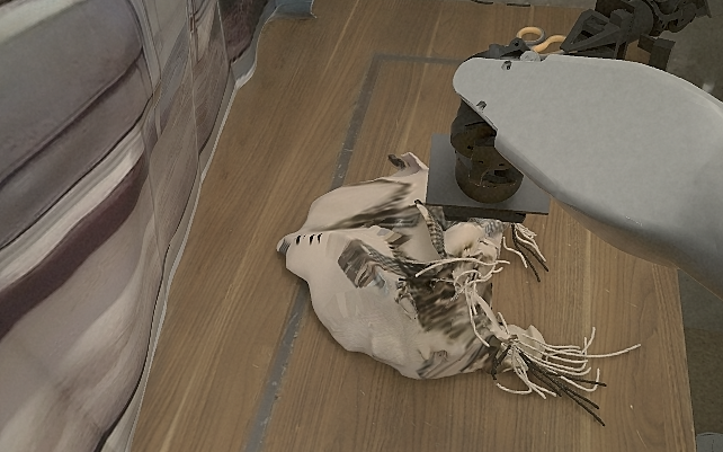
Is the spot at (26, 198) farther from the camera than the scissors at pixel (533, 45), or is it the other way around? Tell me briefly. Answer: The more distant is the scissors at pixel (533, 45).
How much is the distance from the scissors at pixel (533, 45) to the spot at (347, 379)? In millimeters, please. Tell me briefly. Answer: Estimated: 546 mm.
I'm trying to tell which is farther from the camera, the spot at (420, 360) or the spot at (537, 259). Tell me briefly. Answer: The spot at (537, 259).
Give the depth of the spot at (433, 55) relative to the camera. In millimeters, please. Tell me briefly. Answer: The spot at (433, 55) sits about 1392 mm away.
